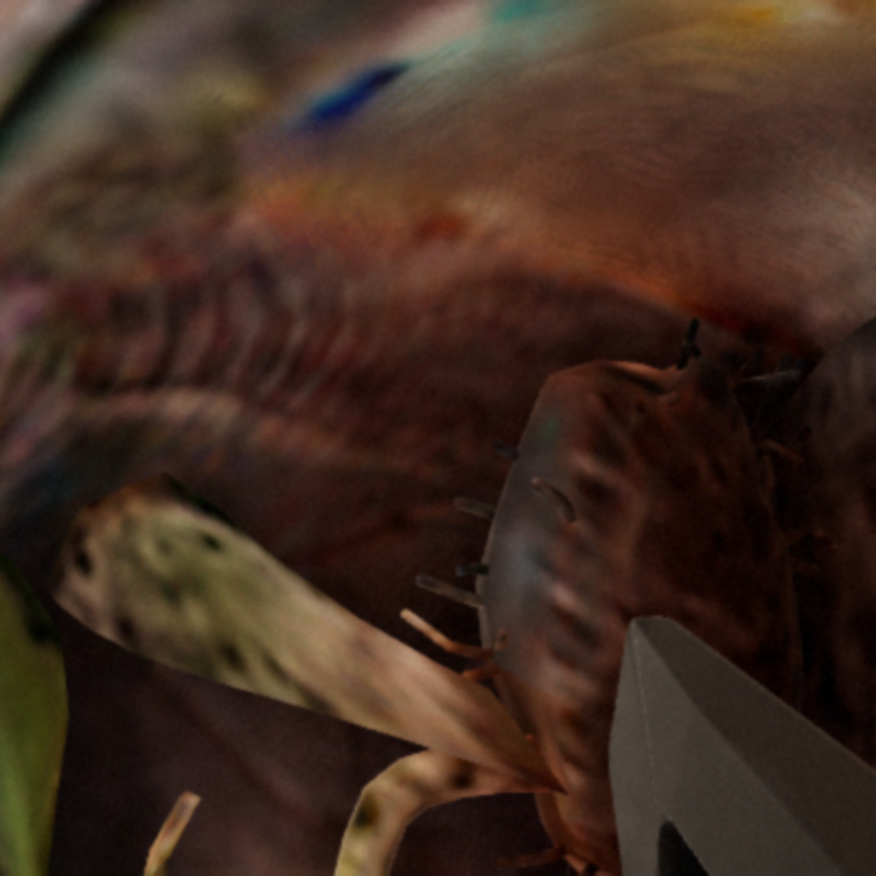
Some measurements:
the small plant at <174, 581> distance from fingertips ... 59 mm
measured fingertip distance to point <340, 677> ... 58 mm
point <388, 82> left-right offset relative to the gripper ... Right by 9 mm
